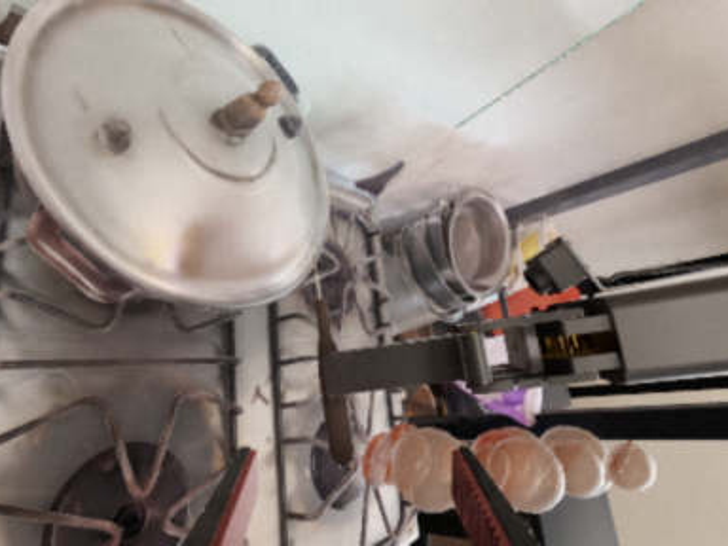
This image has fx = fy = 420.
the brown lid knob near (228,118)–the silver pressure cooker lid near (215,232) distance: 7.6 cm
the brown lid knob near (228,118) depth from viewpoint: 27.5 cm
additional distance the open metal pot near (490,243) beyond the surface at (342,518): 52.5 cm
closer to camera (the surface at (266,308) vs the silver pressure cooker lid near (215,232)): The silver pressure cooker lid near (215,232)
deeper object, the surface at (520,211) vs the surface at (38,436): The surface at (520,211)
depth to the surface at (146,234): 25.2 cm
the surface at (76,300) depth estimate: 33.7 cm
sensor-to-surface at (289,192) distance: 34.1 cm
